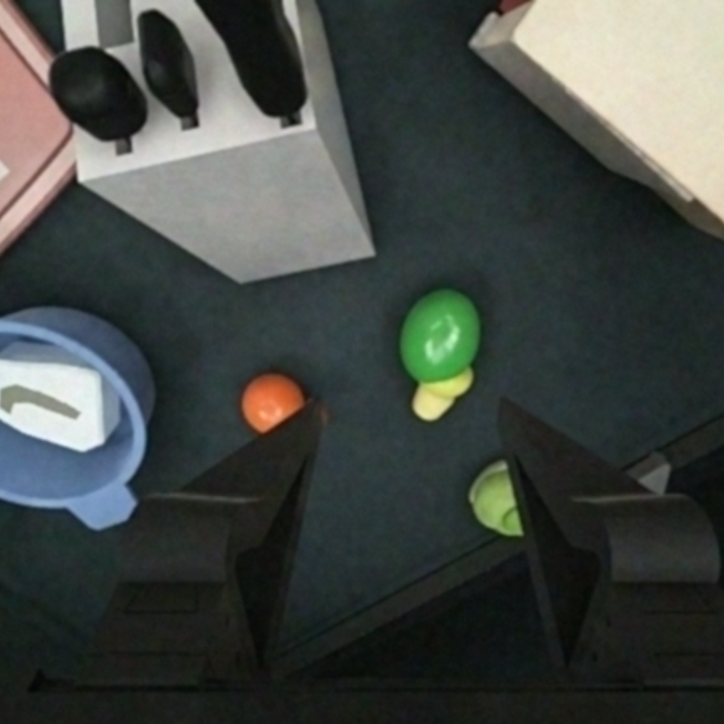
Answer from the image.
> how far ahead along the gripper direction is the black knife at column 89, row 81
Close to 3.7 centimetres.
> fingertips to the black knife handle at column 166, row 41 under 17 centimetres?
yes
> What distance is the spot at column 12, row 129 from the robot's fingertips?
Distance is 23.9 centimetres.
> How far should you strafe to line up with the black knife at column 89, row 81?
Estimate: 8.7 centimetres left.
